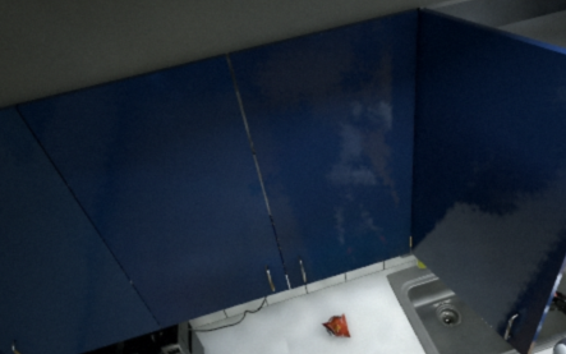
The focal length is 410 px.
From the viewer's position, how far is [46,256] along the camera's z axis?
109.6 cm

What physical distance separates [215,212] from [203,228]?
61 mm

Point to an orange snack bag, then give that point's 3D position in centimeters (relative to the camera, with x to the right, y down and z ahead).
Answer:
(335,322), at (23.1, 64.0, 182.2)

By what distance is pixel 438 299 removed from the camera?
6.657 ft

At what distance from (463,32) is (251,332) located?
1596 mm

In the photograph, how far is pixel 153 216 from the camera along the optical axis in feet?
3.592

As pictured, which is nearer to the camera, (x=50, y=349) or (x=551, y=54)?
(x=551, y=54)

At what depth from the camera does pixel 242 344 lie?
190.5cm

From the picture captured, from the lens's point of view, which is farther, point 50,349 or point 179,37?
point 50,349

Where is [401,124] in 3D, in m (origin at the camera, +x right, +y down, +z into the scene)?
(0.316, -0.139, 1.085)

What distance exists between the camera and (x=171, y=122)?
3.103 ft

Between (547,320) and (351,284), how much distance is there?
89.9 centimetres

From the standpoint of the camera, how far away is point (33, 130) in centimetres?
89.3

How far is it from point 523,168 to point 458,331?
1.334 metres

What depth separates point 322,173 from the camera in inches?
44.35

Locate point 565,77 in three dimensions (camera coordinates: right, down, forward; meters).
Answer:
(0.472, -0.167, 0.670)

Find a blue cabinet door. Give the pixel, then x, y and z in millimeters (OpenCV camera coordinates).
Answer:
(221, 251), at (-179, 216, 1223)

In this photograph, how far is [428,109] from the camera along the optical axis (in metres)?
1.019

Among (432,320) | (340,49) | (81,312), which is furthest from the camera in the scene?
(432,320)
